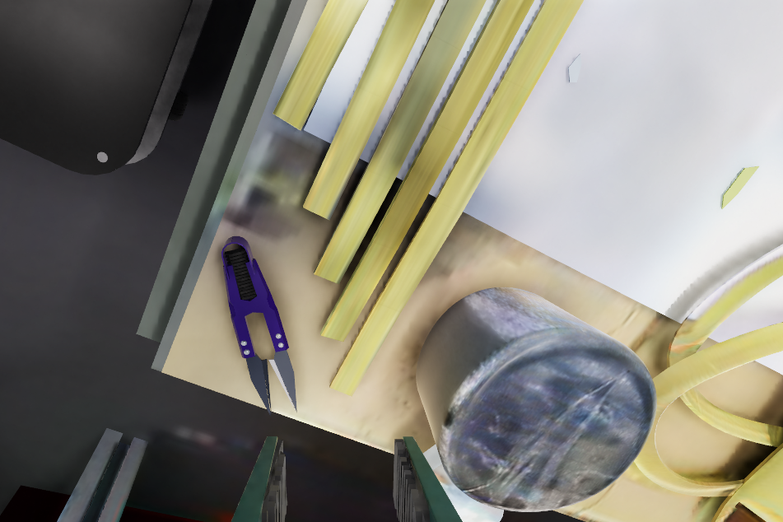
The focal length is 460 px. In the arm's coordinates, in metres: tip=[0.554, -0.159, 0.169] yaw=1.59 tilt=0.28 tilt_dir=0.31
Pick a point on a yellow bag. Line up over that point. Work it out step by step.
Yellow bag: pixel (782, 505)
Going straight down, the gripper lands at: (320, 347)
Gap right in the image ≈ 0.290 m
Gap up in the image ≈ -0.109 m
Image right, in the arm's axes = (cos(yaw), sin(yaw)) = (cos(1.59), sin(1.59)) = (-0.019, 1.000)
Image up, in the arm's axes = (-sin(yaw), cos(yaw)) = (-1.000, -0.019)
Move = gap right * image right + gap up * image up = 0.290 * (-0.019, 1.000) + (-0.109) * (-1.000, -0.019) = (0.103, 0.292) m
New position = tip + move = (0.554, -0.159) + (0.103, 0.292) = (0.657, 0.133) m
Distance to move = sqrt(0.103^2 + 0.292^2) = 0.310 m
Lined up before moving (within 0.02 m)? 0.310 >= 0.02, so no
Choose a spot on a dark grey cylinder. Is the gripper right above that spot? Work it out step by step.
Dark grey cylinder: pixel (513, 426)
Going straight down, the gripper lands at: (320, 347)
Gap right in the image ≈ 0.082 m
Gap up in the image ≈ -0.009 m
Image right, in the arm's axes = (cos(yaw), sin(yaw)) = (cos(1.59), sin(1.59)) = (-0.019, 1.000)
Image up, in the arm's axes = (-sin(yaw), cos(yaw)) = (-1.000, -0.019)
Move = gap right * image right + gap up * image up = 0.082 * (-0.019, 1.000) + (-0.009) * (-1.000, -0.019) = (0.007, 0.082) m
New position = tip + move = (0.554, -0.159) + (0.007, 0.082) = (0.561, -0.077) m
Distance to move = sqrt(0.007^2 + 0.082^2) = 0.082 m
Lined up (within 0.02 m)? 0.082 >= 0.02, so no
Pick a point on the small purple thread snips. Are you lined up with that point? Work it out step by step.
Small purple thread snips: pixel (247, 298)
Going straight down, the gripper lands at: (320, 347)
Gap right in the image ≈ -0.038 m
Gap up in the image ≈ 0.035 m
Image right, in the arm's axes = (cos(yaw), sin(yaw)) = (cos(1.59), sin(1.59)) = (-0.019, 1.000)
Image up, in the arm's axes = (-sin(yaw), cos(yaw)) = (-1.000, -0.019)
Move = gap right * image right + gap up * image up = -0.038 * (-0.019, 1.000) + 0.035 * (-1.000, -0.019) = (-0.034, -0.039) m
New position = tip + move = (0.554, -0.159) + (-0.034, -0.039) = (0.520, -0.198) m
Distance to move = sqrt((-0.034)^2 + (-0.039)^2) = 0.052 m
Lined up (within 0.02 m)? 0.052 >= 0.02, so no
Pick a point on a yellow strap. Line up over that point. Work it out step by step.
Yellow strap: pixel (319, 60)
Going straight down, the gripper lands at: (320, 347)
Gap right in the image ≈ 0.000 m
Gap up in the image ≈ 0.144 m
Image right, in the arm's axes = (cos(yaw), sin(yaw)) = (cos(1.59), sin(1.59)) = (-0.019, 1.000)
Image up, in the arm's axes = (-sin(yaw), cos(yaw)) = (-1.000, -0.019)
Move = gap right * image right + gap up * image up = 0.000 * (-0.019, 1.000) + 0.144 * (-1.000, -0.019) = (-0.144, -0.003) m
New position = tip + move = (0.554, -0.159) + (-0.144, -0.003) = (0.410, -0.162) m
Distance to move = sqrt((-0.144)^2 + (-0.003)^2) = 0.144 m
Lined up before moving (within 0.02 m)? 0.144 >= 0.02, so no
